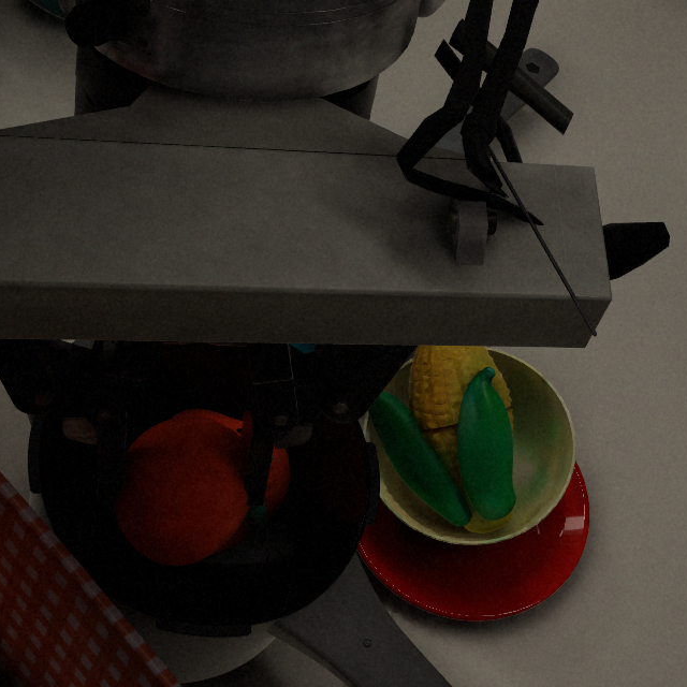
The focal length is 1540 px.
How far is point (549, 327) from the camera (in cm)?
33.1
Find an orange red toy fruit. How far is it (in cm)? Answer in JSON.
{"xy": [162, 487], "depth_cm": 47.6}
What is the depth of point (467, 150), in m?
0.30
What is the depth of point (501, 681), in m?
0.59
